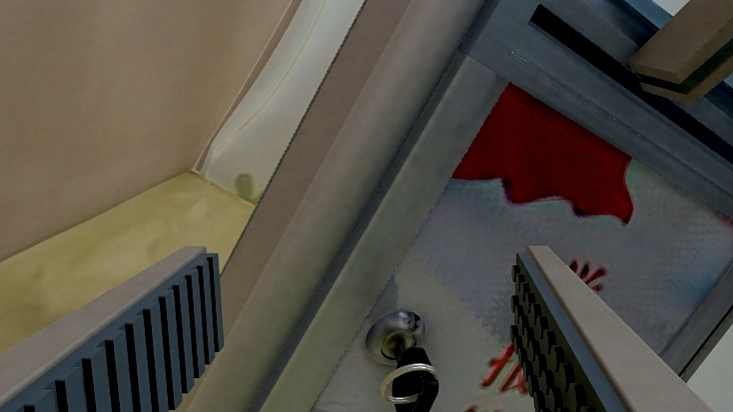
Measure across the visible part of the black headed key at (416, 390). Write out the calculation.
True size ≈ 1.7 cm
Endpoints: (383, 379), (436, 397)
Size in pixels = √((436 - 383)² + (397 - 379)²) = 56 px
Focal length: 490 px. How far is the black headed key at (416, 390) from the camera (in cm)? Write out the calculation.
Distance from the camera = focal length · true size / size in pixels = 490 · 1.7 / 56 = 14.9 cm
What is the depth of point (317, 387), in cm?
16.9
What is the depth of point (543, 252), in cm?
9.0
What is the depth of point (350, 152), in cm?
15.0
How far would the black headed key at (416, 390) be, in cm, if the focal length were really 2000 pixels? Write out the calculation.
Distance from the camera = focal length · true size / size in pixels = 2000 · 1.7 / 56 = 60.7 cm
